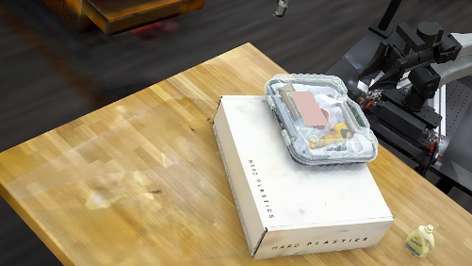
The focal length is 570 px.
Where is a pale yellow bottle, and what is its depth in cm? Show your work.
Location: (422, 239)
Endpoints: (414, 231), (432, 249)
Apparent span = sqrt((432 - 414)^2 + (249 - 231)^2) = 25 px
Physical span: about 6.1 cm
Depth = focal length * physical span / apparent span = 570 * 6.1 / 25 = 139.1 cm
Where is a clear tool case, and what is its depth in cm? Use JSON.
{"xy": [310, 142], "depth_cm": 132.2}
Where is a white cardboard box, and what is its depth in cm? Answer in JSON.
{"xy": [280, 188], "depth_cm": 129.6}
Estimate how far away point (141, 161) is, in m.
1.371
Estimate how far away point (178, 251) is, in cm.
122.0
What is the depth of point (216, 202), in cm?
134.9
